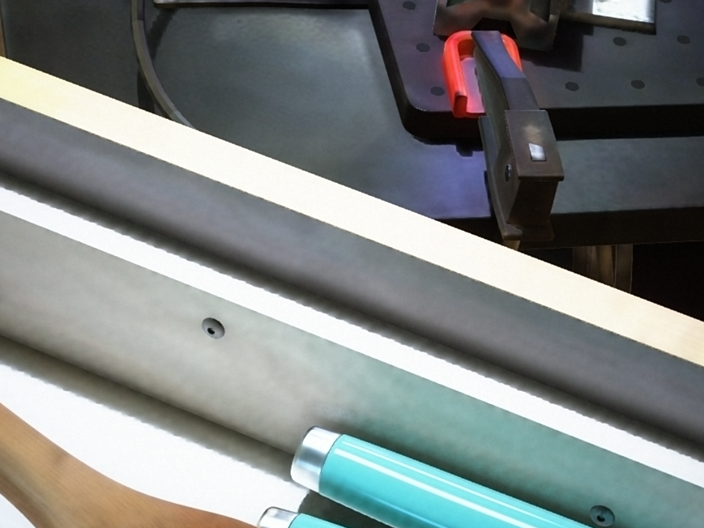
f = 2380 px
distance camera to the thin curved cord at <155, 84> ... 830 millimeters
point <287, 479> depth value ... 746 millimeters
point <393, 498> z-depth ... 713 millimeters
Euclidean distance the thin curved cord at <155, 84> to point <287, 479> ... 162 millimeters
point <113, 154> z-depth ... 731 millimeters
